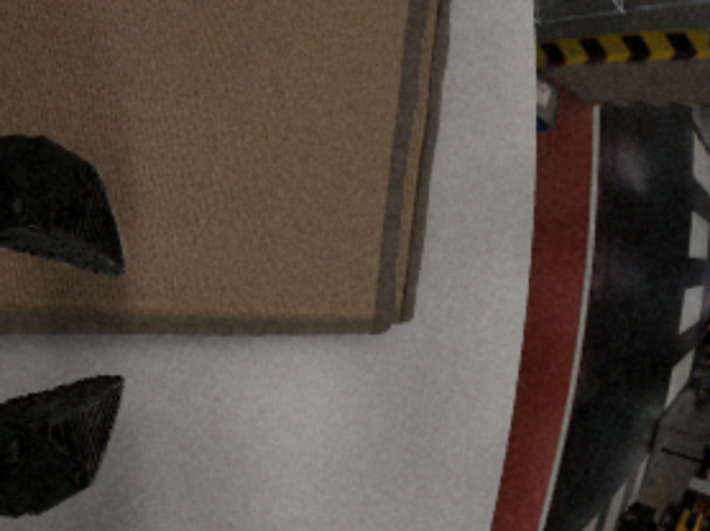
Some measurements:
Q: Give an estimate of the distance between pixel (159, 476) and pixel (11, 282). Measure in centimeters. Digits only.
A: 13.2
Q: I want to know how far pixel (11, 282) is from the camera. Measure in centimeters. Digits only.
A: 18.6
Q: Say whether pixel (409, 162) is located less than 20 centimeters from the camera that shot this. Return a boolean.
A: False
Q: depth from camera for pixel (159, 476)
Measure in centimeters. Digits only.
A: 25.1
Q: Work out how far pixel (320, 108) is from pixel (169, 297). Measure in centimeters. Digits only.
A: 13.8
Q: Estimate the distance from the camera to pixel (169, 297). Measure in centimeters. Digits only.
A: 23.7
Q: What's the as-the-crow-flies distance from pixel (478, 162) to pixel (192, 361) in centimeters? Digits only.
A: 28.4
